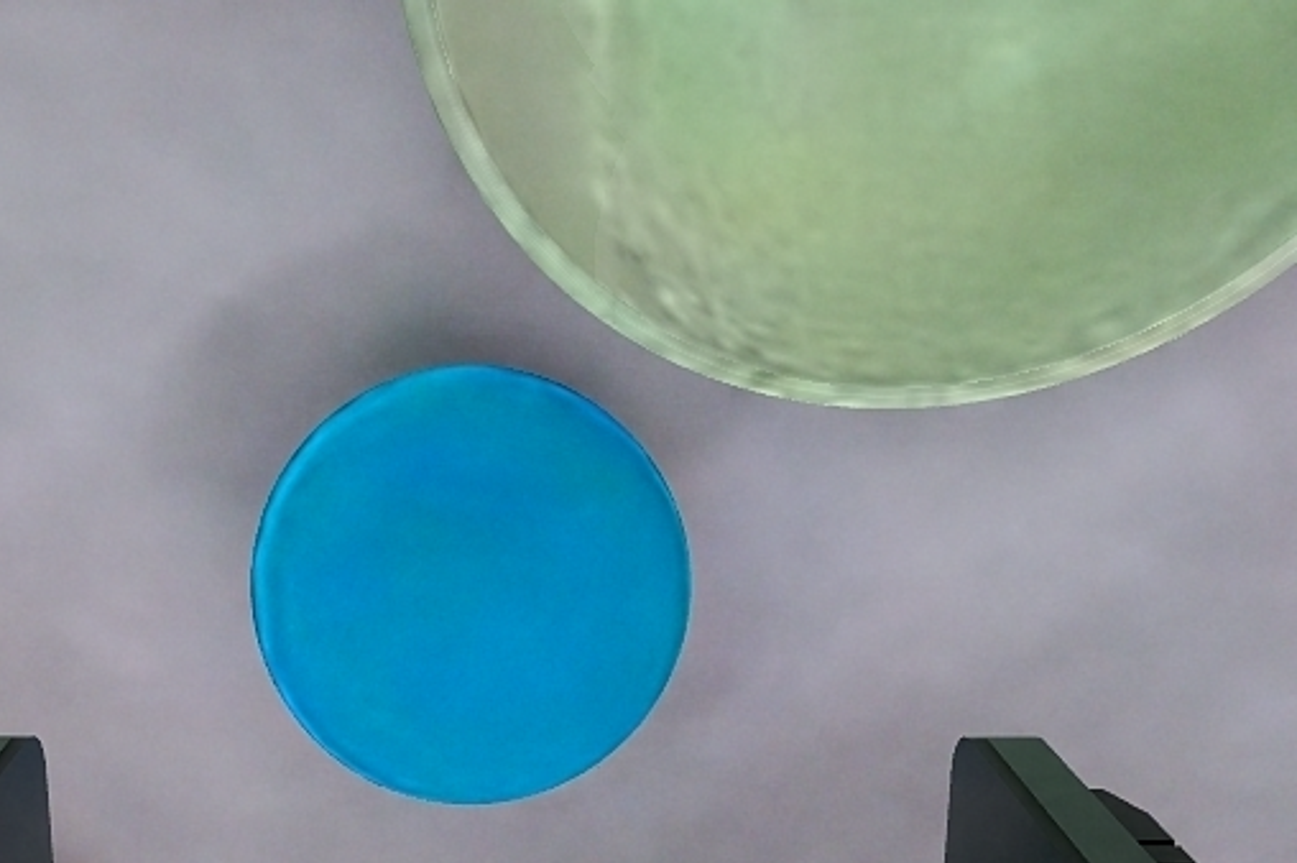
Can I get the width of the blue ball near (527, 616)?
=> About 61 millimeters.
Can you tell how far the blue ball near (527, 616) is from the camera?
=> About 196 millimeters.
